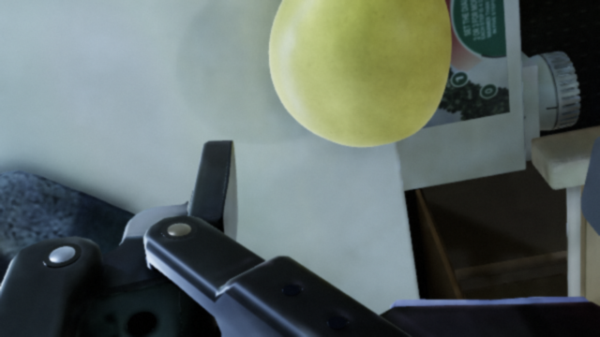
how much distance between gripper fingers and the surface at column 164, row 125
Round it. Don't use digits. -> fifteen centimetres
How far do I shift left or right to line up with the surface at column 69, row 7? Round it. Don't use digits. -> twelve centimetres to the left
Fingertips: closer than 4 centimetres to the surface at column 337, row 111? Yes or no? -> no
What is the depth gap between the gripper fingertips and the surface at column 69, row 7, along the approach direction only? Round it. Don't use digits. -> twelve centimetres
